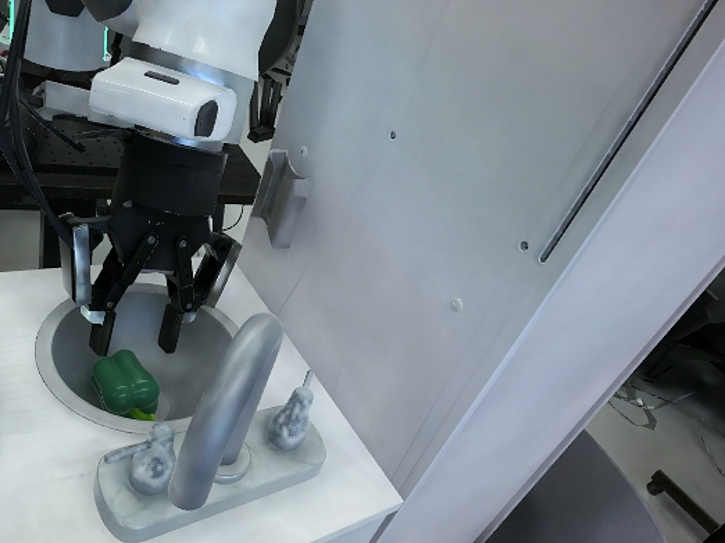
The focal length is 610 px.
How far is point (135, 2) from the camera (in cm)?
41.1
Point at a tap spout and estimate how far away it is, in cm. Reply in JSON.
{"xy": [215, 428], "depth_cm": 26.4}
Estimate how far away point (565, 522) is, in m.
0.704
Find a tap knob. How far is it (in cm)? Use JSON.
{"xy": [296, 410], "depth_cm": 40.5}
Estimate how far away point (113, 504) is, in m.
0.355
